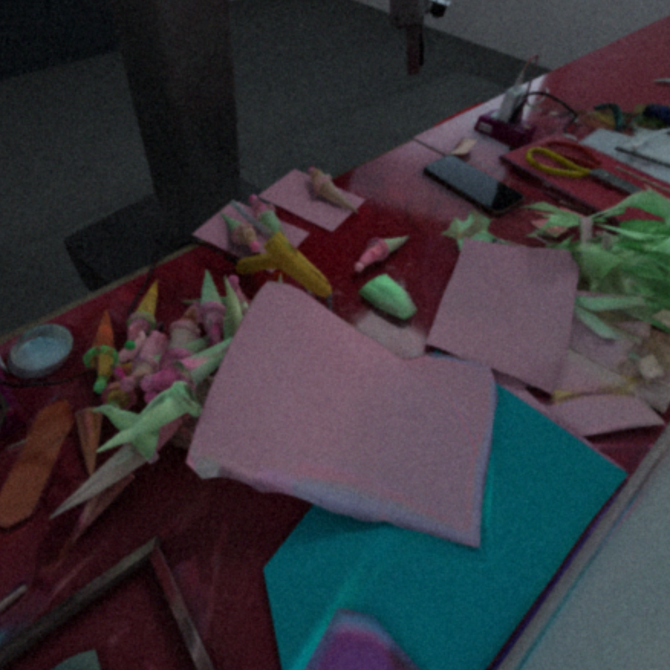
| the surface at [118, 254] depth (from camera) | 99.6 centimeters |
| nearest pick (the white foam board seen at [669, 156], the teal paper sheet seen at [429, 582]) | the teal paper sheet |
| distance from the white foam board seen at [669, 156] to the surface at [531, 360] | 60.4 centimeters |
